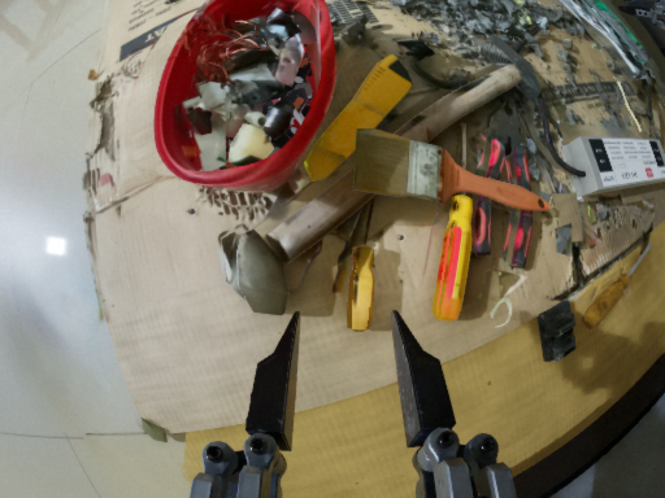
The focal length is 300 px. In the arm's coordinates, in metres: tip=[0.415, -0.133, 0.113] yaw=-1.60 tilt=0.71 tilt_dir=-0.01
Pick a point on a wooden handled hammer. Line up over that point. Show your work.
Wooden handled hammer: at (437, 114)
Going straight down, the gripper lands at: (341, 298)
Offset right in the image ~ 0.085 m
Offset up in the image ~ 0.158 m
Image right, in the arm's axes = (cos(yaw), sin(yaw)) = (cos(-1.60), sin(-1.60)) = (-0.029, -1.000)
Image up, in the arm's axes = (-sin(yaw), cos(yaw)) = (1.000, -0.029)
Move = offset right * image right + offset up * image up = 0.085 * (-0.029, -1.000) + 0.158 * (1.000, -0.029) = (0.156, -0.090) m
New position = tip + move = (0.415, -0.133) + (0.156, -0.090) = (0.571, -0.223) m
Length of the move = sqrt(0.156**2 + (-0.090)**2) = 0.180 m
Lined up already (within 0.02 m)? 0.180 >= 0.02, so no
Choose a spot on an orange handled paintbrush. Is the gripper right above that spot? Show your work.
Orange handled paintbrush: at (376, 169)
Going straight down, the gripper lands at: (341, 298)
Offset right in the image ~ 0.026 m
Offset up in the image ~ 0.098 m
Image right, in the arm's axes = (cos(yaw), sin(yaw)) = (cos(-1.60), sin(-1.60)) = (-0.029, -1.000)
Image up, in the arm's axes = (-sin(yaw), cos(yaw)) = (1.000, -0.029)
Move = offset right * image right + offset up * image up = 0.026 * (-0.029, -1.000) + 0.098 * (1.000, -0.029) = (0.097, -0.029) m
New position = tip + move = (0.415, -0.133) + (0.097, -0.029) = (0.512, -0.162) m
Length of the move = sqrt(0.097**2 + (-0.029)**2) = 0.101 m
Lined up (within 0.02 m)? 0.101 >= 0.02, so no
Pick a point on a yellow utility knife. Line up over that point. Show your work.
Yellow utility knife: at (381, 96)
Going straight down, the gripper lands at: (341, 298)
Offset right in the image ~ 0.038 m
Offset up in the image ~ 0.182 m
Image right, in the arm's axes = (cos(yaw), sin(yaw)) = (cos(-1.60), sin(-1.60)) = (-0.029, -1.000)
Image up, in the arm's axes = (-sin(yaw), cos(yaw)) = (1.000, -0.029)
Move = offset right * image right + offset up * image up = 0.038 * (-0.029, -1.000) + 0.182 * (1.000, -0.029) = (0.181, -0.043) m
New position = tip + move = (0.415, -0.133) + (0.181, -0.043) = (0.596, -0.176) m
Length of the move = sqrt(0.181**2 + (-0.043)**2) = 0.186 m
Lined up already (within 0.02 m)? 0.186 >= 0.02, so no
